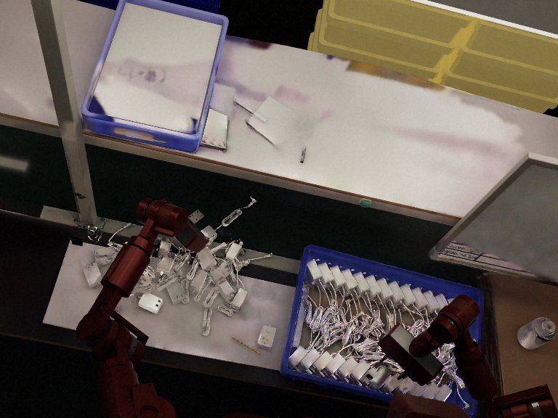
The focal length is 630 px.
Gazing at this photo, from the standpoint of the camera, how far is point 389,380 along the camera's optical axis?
164.3cm

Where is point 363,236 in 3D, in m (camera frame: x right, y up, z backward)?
(0.247, -0.079, -1.844)

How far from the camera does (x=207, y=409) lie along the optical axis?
2.25 m

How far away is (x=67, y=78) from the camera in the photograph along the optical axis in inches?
45.22

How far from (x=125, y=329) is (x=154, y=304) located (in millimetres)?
304

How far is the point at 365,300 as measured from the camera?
1739 mm

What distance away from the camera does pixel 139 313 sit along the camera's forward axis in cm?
161.4

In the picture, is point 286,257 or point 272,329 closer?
point 272,329

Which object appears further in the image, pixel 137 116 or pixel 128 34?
pixel 128 34

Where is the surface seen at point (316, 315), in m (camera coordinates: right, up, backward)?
(0.099, -0.282, -1.677)

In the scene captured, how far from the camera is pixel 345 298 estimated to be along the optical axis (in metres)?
1.74

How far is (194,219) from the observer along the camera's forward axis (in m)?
1.60

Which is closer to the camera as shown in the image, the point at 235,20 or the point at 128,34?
the point at 128,34

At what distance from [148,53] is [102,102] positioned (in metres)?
0.17

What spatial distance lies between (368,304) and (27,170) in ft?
3.30

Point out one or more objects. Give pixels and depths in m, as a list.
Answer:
- blue crate (168, 136): 1.323 m
- white power adapter (208, 229): 1.729 m

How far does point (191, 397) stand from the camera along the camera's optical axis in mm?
2260

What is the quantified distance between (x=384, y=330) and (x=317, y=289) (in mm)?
214
